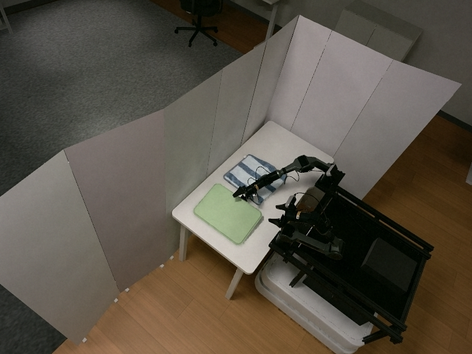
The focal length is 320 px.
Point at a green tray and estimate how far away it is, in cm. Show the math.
Pixel: (222, 204)
Opposite edges: (204, 196), (251, 230)
Apparent size = √((251 - 204)² + (230 - 196)²) = 58 px
Actual size ≈ 36.7 cm
Distance from the camera = focal length · actual size / apparent size = 320 · 36.7 / 58 = 202.5 cm
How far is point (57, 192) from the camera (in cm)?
116.7
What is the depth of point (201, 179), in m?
2.13
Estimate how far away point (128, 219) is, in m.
1.69
